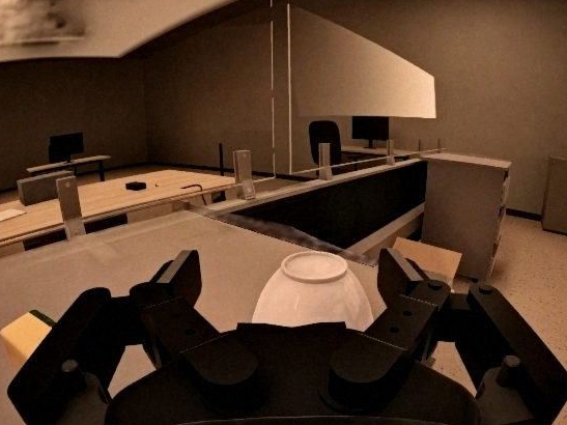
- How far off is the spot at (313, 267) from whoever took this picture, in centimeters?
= 31
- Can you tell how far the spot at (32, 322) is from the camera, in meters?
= 0.13
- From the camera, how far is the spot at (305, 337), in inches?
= 3
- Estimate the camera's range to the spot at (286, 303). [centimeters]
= 28
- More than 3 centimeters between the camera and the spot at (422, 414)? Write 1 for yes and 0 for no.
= 1
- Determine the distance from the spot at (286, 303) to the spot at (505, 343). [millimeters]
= 224
